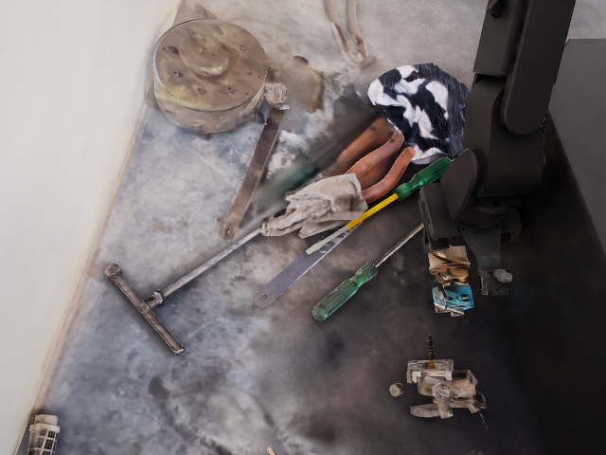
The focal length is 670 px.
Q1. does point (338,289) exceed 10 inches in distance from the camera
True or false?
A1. true

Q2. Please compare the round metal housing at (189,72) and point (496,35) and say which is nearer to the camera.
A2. point (496,35)

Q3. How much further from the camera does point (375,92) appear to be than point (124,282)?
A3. roughly 6.8 inches

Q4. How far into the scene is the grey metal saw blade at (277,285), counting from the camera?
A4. roughly 32.2 inches

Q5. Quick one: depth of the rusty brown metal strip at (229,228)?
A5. roughly 33.3 inches

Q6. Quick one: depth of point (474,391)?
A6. roughly 28.8 inches

